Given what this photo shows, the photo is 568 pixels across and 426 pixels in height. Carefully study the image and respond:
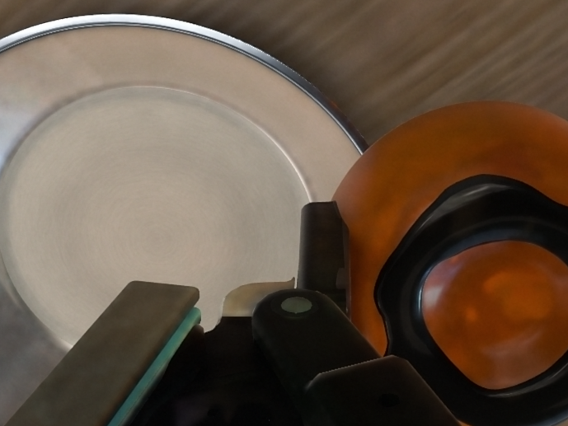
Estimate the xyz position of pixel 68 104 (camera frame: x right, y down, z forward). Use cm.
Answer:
(-5.6, -2.9, 23.8)

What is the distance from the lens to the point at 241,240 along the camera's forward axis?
254mm

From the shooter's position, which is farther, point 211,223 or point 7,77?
point 211,223

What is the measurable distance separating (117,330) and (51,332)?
164mm

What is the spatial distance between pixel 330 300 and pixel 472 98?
126 mm

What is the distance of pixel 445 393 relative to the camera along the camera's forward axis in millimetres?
156

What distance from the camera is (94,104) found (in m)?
0.239

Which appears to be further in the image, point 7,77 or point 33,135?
point 33,135

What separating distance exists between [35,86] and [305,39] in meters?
0.069

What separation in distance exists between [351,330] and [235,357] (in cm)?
1.7

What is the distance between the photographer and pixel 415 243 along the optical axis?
0.470 feet

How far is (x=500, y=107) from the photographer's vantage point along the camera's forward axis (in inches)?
6.09

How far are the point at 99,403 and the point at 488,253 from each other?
76mm

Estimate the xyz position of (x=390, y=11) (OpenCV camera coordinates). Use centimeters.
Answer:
(2.7, -5.1, 22.7)

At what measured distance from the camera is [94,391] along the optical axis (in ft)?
0.330

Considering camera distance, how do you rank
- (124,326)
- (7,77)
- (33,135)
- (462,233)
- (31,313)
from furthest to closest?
(31,313) → (33,135) → (7,77) → (462,233) → (124,326)

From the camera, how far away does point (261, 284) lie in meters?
0.141

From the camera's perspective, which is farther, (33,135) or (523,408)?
(33,135)

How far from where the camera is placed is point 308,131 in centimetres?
22.7

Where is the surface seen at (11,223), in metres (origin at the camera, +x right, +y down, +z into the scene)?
(-0.076, 0.003, 0.255)

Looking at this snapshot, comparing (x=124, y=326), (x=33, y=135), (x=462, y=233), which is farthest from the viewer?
(x=33, y=135)

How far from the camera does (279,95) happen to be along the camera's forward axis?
22.0 cm
